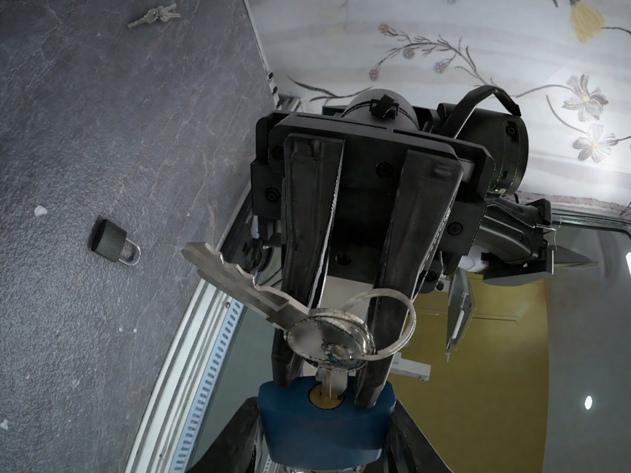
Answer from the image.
The black padlock seen at (110, 238) appears at a camera distance of 0.253 metres.
The spot at (70, 307) sits 0.223 metres from the camera.
The camera sees the spot at (540, 203) at a depth of 0.326 metres.
The range from the camera to the spot at (0, 112) is 0.142 metres.
